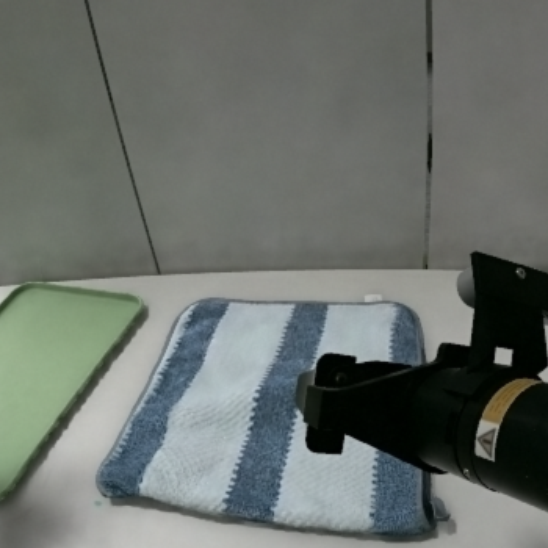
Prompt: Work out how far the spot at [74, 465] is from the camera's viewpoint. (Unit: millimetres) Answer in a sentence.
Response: The distance from the camera to the spot at [74, 465] is 593 millimetres.

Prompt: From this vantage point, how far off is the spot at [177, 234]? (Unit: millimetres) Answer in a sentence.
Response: The distance from the camera to the spot at [177, 234] is 840 millimetres.

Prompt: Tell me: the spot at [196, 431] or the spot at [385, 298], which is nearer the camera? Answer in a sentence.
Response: Measured from the camera, the closer of the spot at [196, 431] and the spot at [385, 298] is the spot at [196, 431].

